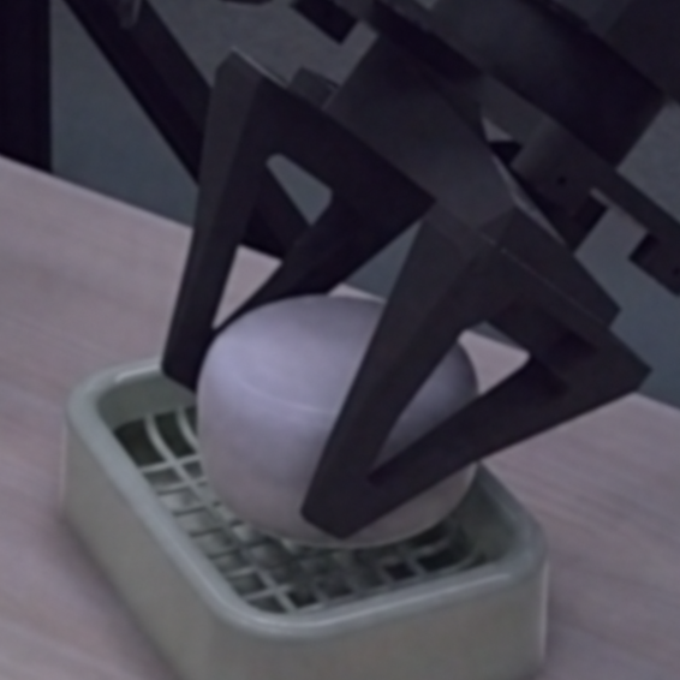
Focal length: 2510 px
### Is the spot at pixel (22, 244) more in the foreground than the spot at pixel (442, 133)? Return a boolean.
False

### Which one is closer to the lens, the light green basket located at (299, 656) or the spot at pixel (672, 133), in this image?
The light green basket located at (299, 656)

### How far into the scene is the spot at pixel (185, 561), counting from the camera?
571 mm

### Say whether the spot at pixel (41, 236) is located less than 1000 mm from the camera that shot this. Return a boolean.
True

